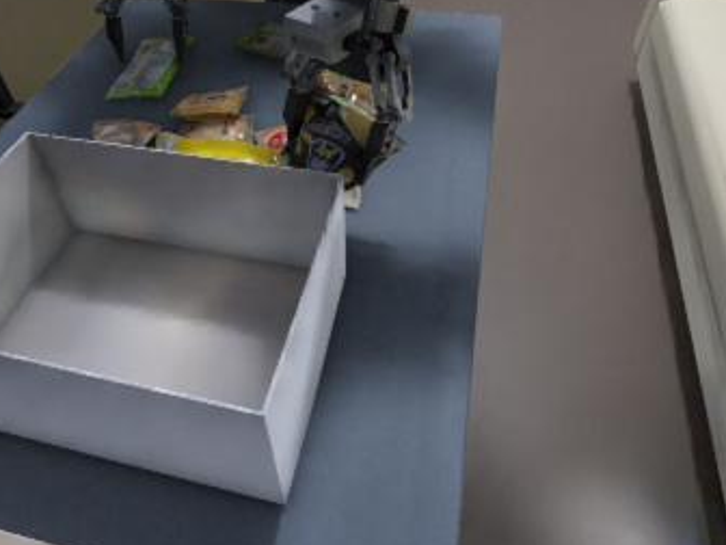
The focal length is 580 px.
[request] So how far away from us is the golden brown cracker pack at [212, 109] in this picture?
A) 66.0 cm
B) 39.8 cm
[reply] A
[request] Estimate the real-world distance between pixel [586, 485] and the green long pack at [152, 65].
A) 55.5 cm
B) 93.9 cm
C) 19.4 cm
D) 32.8 cm
[reply] B
[request] Determine whether the green long pack at [152, 65] or pixel [402, 65] is closer to the camera.
A) pixel [402, 65]
B) the green long pack at [152, 65]
[reply] A
[request] distance camera the white open box at [178, 362]
A) 21.8 cm
B) 47.6 cm
C) 10.0 cm
D) 4.6 cm
[reply] B
[request] What's the length of the vector from the golden brown cracker pack at [212, 109] to the white open box at [178, 362]?
A) 103.1 cm
B) 32.5 cm
C) 18.2 cm
D) 57.9 cm
[reply] B
